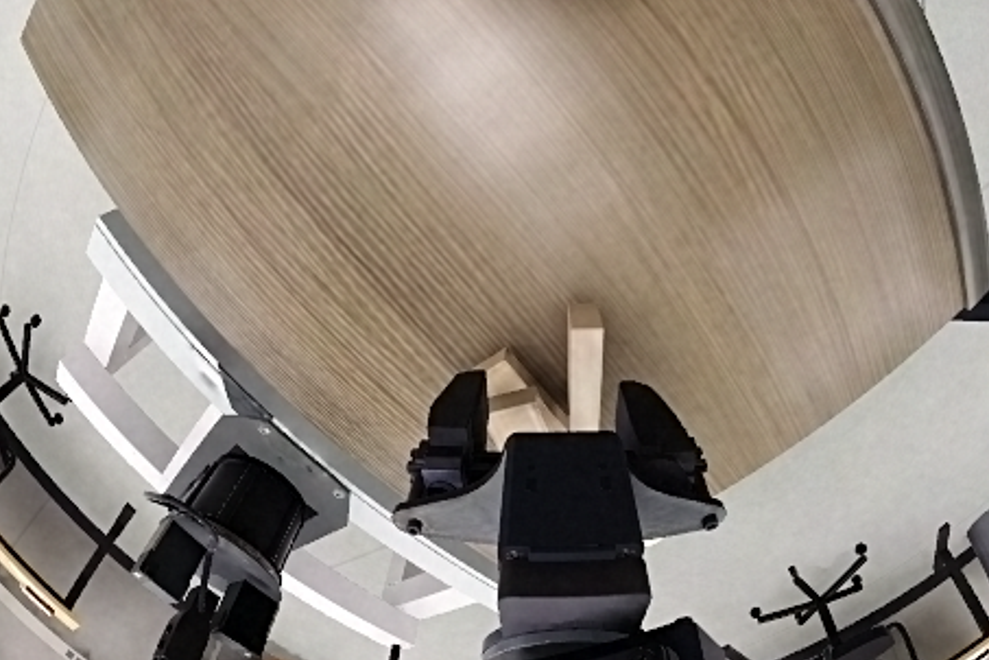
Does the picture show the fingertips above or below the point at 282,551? In the picture, the fingertips are above the point at 282,551.
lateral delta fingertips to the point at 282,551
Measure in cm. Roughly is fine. I'd say 20 cm left.
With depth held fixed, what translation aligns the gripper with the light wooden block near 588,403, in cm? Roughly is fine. 2 cm right and 2 cm down to line up with the light wooden block near 588,403.
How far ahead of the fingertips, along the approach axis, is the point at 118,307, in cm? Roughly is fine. It's 11 cm.
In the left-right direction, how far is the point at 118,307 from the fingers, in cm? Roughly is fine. Looks like 38 cm left.
